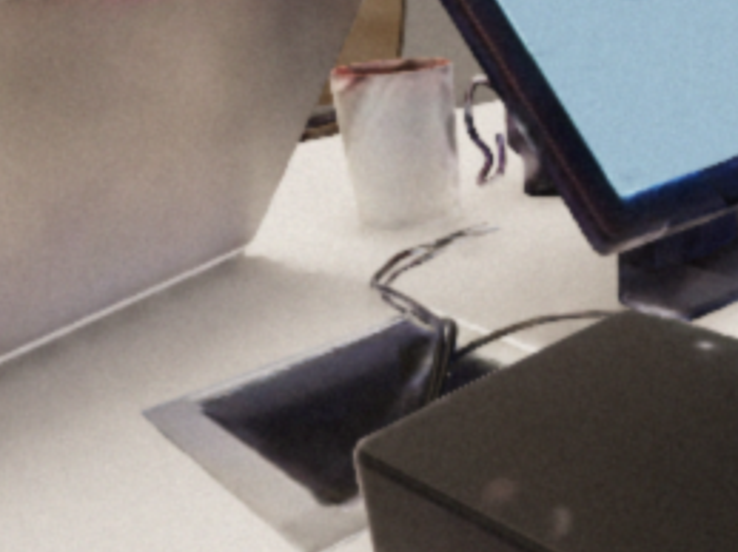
From the camera, how far is the cup @ [420, 112]?
Roughly 649 millimetres.
Could you check which is nearer to the camera, the spot at [614, 354] or the tablet @ [716, 103]?
The spot at [614, 354].
I want the depth gap: how far behind the spot at [653, 382] is the spot at [95, 75]?
Roughly 171 millimetres.
I'd like to know which is nearer the camera: the spot at [423, 507] or the spot at [531, 322].
The spot at [423, 507].
Is the spot at [465, 530] set back farther from the camera than the spot at [98, 27]? Write 1 for yes and 0 for no.
0
